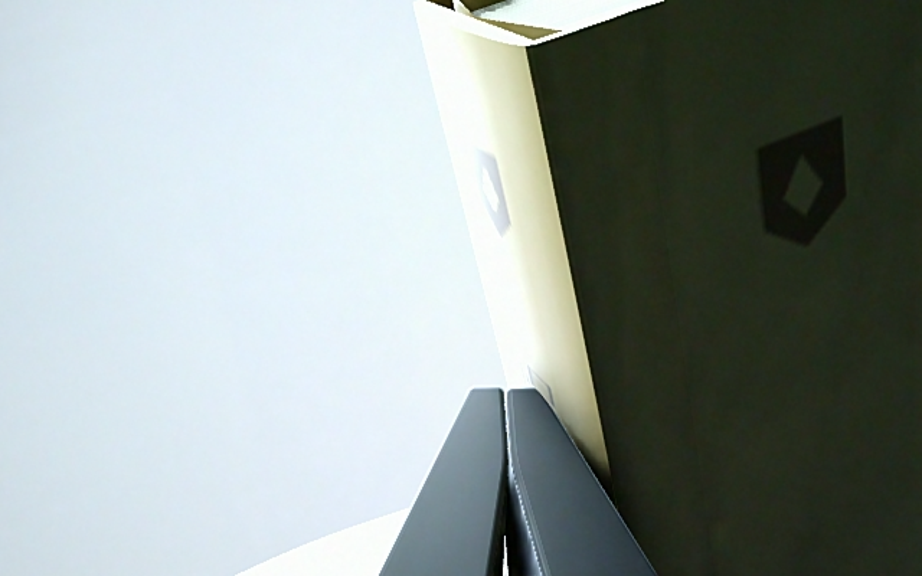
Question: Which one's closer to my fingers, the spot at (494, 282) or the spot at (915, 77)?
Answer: spot at (494, 282)

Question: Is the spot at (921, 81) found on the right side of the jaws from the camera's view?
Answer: Yes.

